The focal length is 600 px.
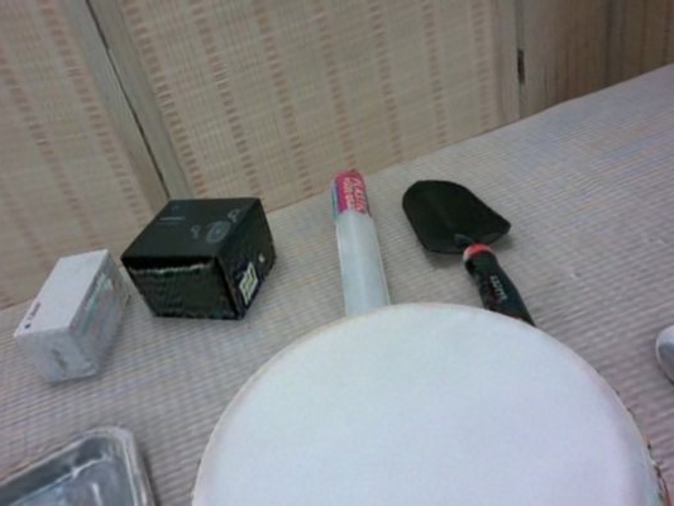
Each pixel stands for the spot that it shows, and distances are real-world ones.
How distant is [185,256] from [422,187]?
0.30 metres

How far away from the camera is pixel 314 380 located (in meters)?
0.32

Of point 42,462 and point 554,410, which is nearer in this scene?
point 554,410

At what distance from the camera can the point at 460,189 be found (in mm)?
674

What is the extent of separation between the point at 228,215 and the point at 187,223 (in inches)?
1.68

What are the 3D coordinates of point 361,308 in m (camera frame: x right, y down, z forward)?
(0.020, 0.046, 0.503)

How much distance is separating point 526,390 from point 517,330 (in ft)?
0.13

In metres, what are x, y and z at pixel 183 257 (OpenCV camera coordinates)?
(-0.142, 0.004, 0.554)

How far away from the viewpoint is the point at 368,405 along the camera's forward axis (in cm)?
29.9

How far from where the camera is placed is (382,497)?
0.26 m

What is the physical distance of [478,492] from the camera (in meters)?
0.25

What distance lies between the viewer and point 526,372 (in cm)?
29.4

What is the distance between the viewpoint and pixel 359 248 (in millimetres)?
572

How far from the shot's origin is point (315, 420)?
0.979 ft

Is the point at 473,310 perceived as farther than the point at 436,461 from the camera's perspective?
Yes

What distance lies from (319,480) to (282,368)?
0.250ft

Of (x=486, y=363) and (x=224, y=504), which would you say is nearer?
(x=224, y=504)

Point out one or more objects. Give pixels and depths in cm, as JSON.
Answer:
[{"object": "white box", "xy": [82, 301], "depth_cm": 56.1}, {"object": "black box", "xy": [221, 280], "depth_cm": 55.8}]
